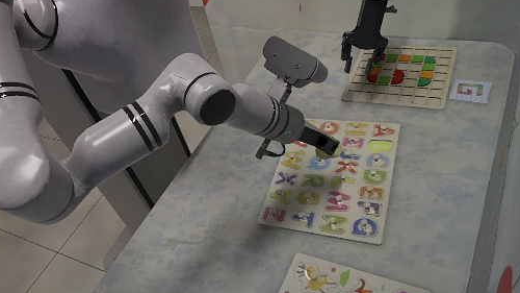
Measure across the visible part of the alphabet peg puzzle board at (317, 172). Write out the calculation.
Actual size ≈ 22.7 cm
Opposite edges: (277, 165), (390, 185)
Size in pixels = √((390 − 277)² + (185 − 165)²) = 115 px
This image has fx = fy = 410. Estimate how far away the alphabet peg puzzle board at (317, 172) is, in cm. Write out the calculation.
Distance = focal length × actual size ÷ size in pixels = 410 × 22.7 ÷ 115 = 80.9 cm
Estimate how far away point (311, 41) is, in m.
1.150
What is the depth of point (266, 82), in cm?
107.1
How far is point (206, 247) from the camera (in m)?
0.779
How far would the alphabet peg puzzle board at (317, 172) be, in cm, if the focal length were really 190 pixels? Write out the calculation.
Distance = focal length × actual size ÷ size in pixels = 190 × 22.7 ÷ 115 = 37.5 cm
